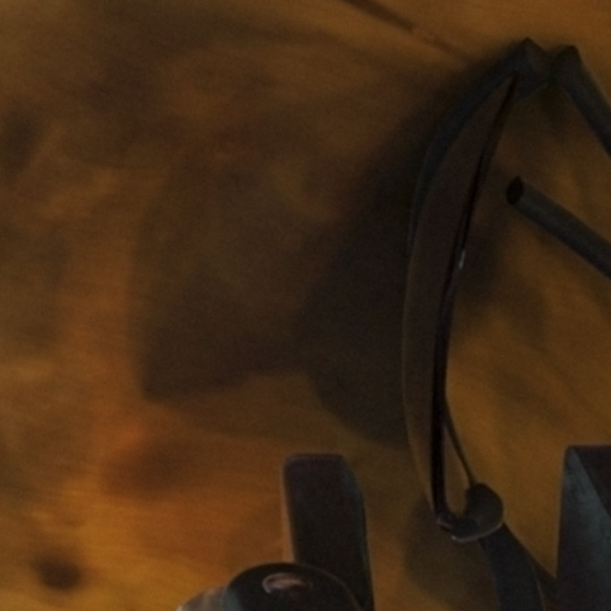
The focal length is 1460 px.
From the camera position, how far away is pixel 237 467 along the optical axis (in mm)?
244

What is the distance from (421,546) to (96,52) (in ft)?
0.368

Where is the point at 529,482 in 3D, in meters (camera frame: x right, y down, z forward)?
(0.039, 0.031, 0.255)

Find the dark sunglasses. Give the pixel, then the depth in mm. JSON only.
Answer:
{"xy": [437, 463], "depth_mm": 200}

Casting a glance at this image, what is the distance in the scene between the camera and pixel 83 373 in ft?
0.740

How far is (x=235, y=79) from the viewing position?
198mm

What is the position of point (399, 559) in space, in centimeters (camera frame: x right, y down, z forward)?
(1.7, 4.5, 26.0)

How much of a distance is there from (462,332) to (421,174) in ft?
0.120

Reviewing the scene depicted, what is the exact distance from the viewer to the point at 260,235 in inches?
8.69

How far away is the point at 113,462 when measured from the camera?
0.234 metres

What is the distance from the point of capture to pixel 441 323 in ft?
0.626

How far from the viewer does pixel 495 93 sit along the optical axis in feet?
0.645

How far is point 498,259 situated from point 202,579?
0.249 feet

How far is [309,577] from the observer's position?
128 millimetres
